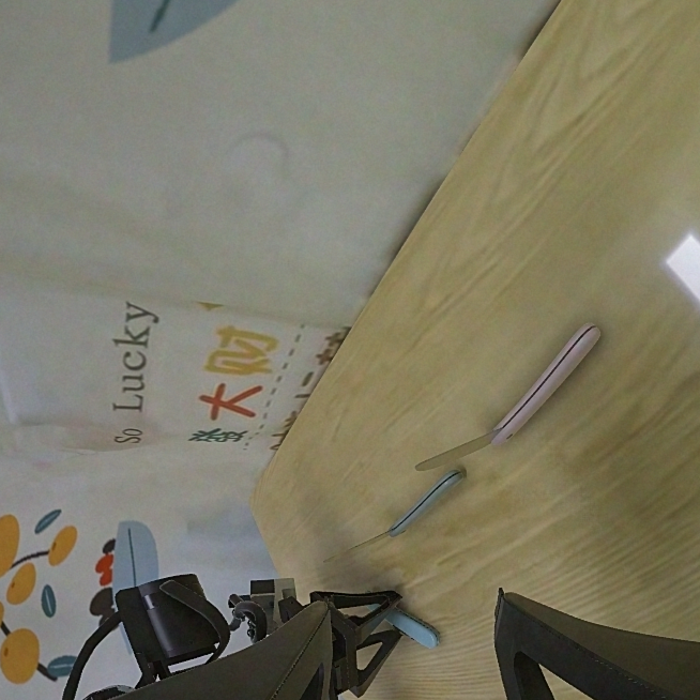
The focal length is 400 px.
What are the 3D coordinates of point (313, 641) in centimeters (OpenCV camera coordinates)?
(-0.8, 5.7, 6.4)

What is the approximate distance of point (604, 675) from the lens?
0.122 ft

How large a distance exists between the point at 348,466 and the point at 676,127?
0.359 metres

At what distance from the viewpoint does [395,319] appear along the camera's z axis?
0.306 metres

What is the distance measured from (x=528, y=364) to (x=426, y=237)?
117 millimetres

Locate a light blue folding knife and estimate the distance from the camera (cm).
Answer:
[428, 638], 27.6 cm

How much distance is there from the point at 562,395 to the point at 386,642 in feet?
0.916

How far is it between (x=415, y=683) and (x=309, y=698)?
354 mm

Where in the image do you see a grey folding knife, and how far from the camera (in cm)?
(447, 483), 24.7 cm

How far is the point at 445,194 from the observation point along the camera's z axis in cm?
25.9

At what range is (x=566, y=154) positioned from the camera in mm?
187

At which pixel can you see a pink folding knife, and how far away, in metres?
[529,404], 0.201 metres

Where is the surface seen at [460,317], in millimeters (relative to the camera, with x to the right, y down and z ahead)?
(73, -21, 258)

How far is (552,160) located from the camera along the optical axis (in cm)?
19.4

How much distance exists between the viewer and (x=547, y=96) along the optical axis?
0.189 meters

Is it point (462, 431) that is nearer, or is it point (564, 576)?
point (564, 576)

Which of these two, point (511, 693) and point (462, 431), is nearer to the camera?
point (511, 693)

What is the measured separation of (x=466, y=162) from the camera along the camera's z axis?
243 millimetres

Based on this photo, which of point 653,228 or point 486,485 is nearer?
point 653,228

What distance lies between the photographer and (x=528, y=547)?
0.720 ft
